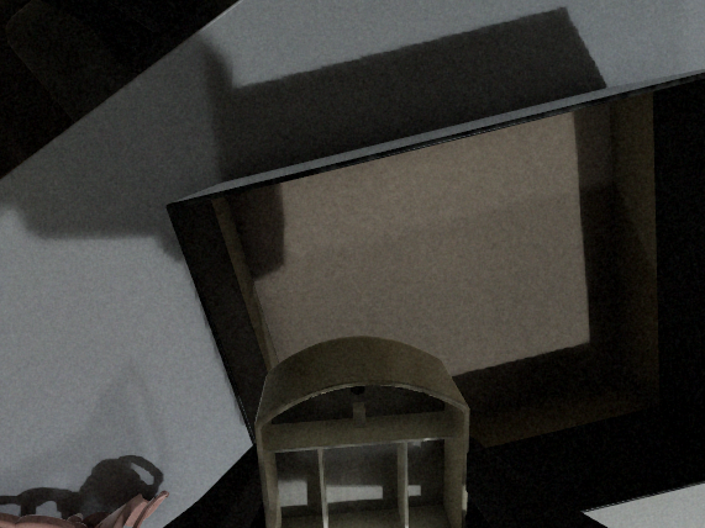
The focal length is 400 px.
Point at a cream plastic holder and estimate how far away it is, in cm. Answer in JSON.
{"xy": [382, 464], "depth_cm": 10.2}
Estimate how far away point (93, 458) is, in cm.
22.6
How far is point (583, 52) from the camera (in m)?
0.18
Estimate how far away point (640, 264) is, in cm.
19.4
